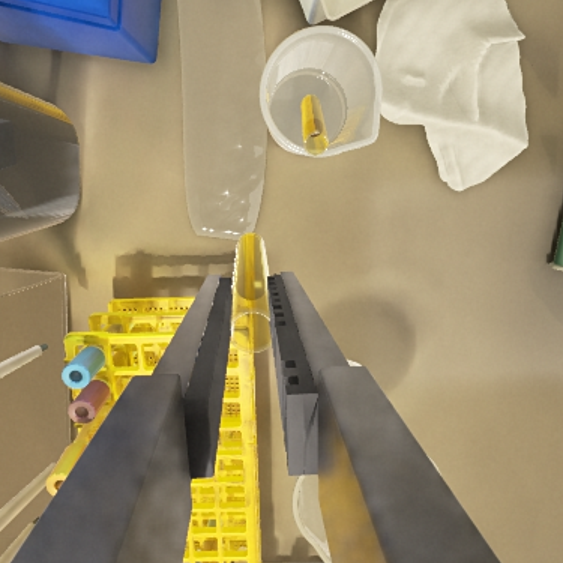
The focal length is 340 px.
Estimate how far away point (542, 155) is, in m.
0.240
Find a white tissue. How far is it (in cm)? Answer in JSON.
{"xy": [433, 86], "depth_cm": 22.4}
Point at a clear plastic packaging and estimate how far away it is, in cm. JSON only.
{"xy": [227, 41], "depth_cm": 22.5}
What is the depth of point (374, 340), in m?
0.269
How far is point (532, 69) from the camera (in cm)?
22.9
